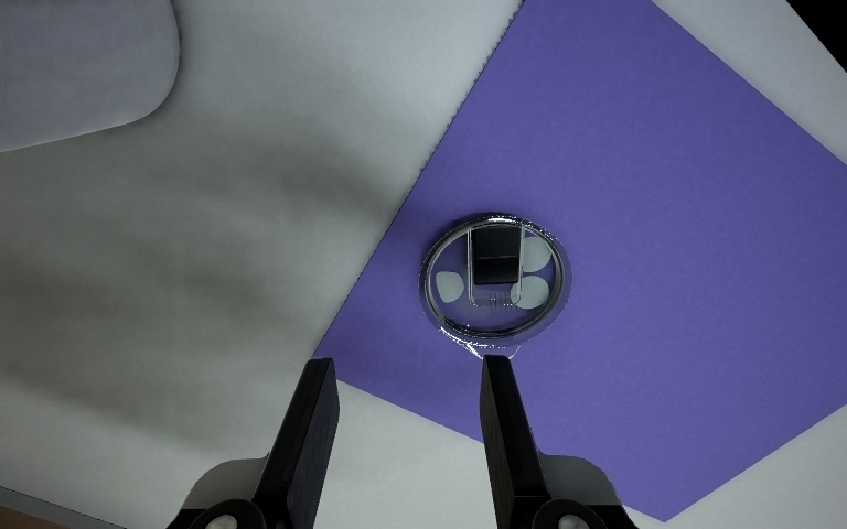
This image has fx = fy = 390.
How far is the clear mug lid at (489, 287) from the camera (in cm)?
21.5
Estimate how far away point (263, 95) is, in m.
0.183
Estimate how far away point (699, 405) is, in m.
0.265
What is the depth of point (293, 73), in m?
0.178
